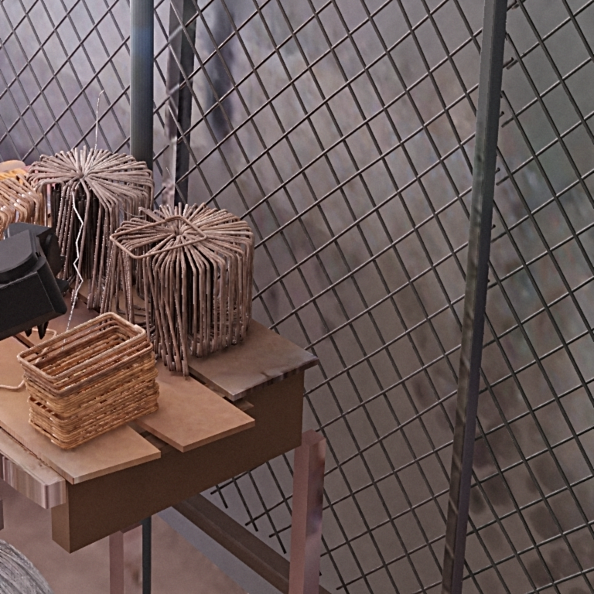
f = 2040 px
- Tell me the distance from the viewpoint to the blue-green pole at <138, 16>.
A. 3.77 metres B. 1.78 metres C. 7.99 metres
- A
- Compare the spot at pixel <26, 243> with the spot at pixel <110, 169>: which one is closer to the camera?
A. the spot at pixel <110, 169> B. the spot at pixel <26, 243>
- B
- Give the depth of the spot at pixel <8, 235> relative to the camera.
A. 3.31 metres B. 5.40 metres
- A
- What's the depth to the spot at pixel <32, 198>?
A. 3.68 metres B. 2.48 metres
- A
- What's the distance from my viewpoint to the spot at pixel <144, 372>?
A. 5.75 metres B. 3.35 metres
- B
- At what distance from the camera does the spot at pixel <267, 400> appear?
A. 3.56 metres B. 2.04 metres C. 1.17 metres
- A
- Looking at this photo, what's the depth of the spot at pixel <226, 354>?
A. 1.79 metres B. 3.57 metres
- B
